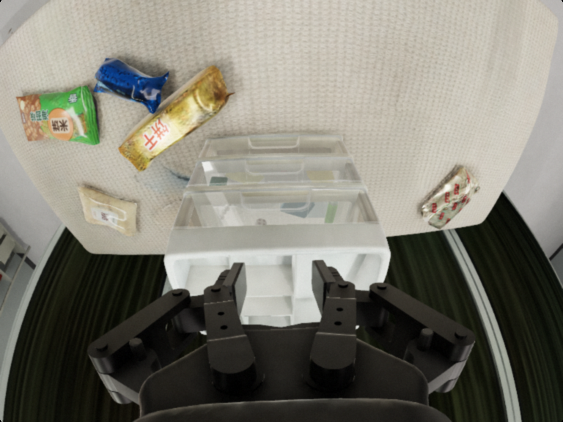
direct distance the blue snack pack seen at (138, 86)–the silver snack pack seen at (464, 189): 57.9 centimeters.
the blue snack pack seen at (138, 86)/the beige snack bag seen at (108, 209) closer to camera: The blue snack pack.
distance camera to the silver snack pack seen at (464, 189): 38.6 centimeters.
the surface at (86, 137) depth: 29.1 centimeters.
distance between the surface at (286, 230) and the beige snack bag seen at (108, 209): 41.4 centimeters.
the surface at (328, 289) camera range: 11.7 centimeters.
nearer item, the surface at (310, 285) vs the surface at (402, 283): The surface at (310, 285).
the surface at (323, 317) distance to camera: 7.6 centimeters.
